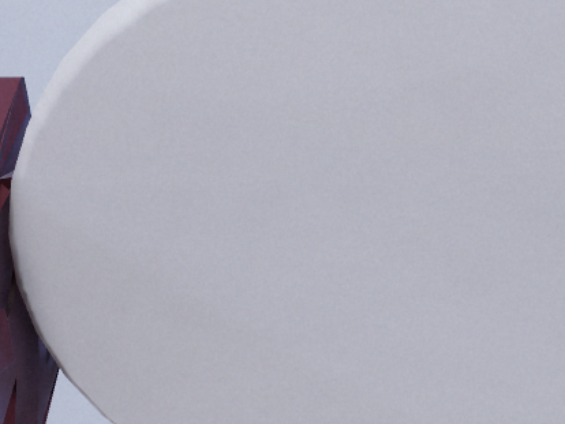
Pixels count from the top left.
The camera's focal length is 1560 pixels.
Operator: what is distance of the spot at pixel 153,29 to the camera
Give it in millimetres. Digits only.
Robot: 81
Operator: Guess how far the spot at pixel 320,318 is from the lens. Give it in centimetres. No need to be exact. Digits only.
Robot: 9
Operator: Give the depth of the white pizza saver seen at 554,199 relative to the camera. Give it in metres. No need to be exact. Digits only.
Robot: 0.09
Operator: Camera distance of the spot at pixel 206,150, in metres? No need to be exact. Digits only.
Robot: 0.09
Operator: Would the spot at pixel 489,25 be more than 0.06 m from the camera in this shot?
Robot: Yep.
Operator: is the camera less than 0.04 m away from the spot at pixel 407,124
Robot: Nope.
